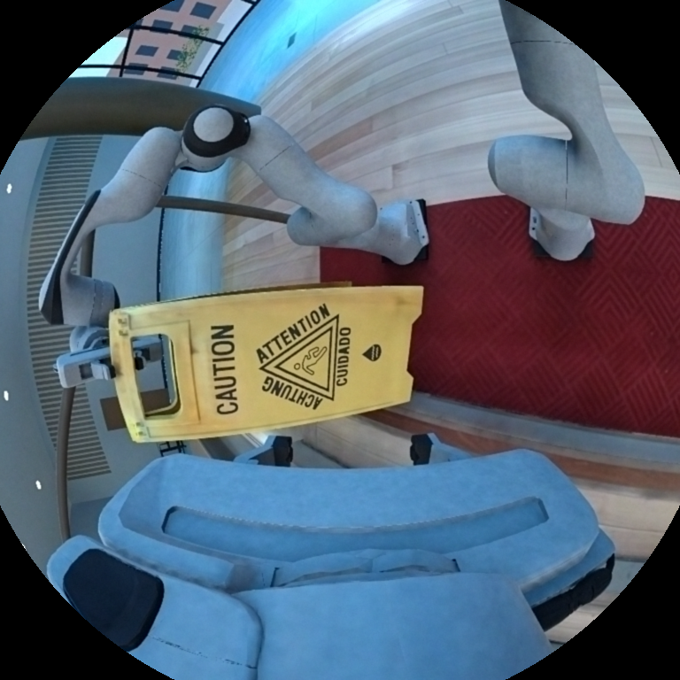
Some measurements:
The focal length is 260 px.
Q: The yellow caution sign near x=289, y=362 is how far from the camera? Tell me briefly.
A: Approximately 0.434m.
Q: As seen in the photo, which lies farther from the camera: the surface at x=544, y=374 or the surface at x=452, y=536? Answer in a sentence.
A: The surface at x=544, y=374, it's more distant.
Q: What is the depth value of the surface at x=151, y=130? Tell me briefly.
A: About 0.269m from the camera.
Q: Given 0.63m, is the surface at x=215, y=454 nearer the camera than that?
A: No
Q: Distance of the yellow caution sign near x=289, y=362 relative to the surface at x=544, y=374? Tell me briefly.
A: Just about 0.645m.
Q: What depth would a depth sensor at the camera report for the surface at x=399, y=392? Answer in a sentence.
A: I'd say 0.620m.
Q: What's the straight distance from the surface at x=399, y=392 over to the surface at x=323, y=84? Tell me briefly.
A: Close to 1.644m.
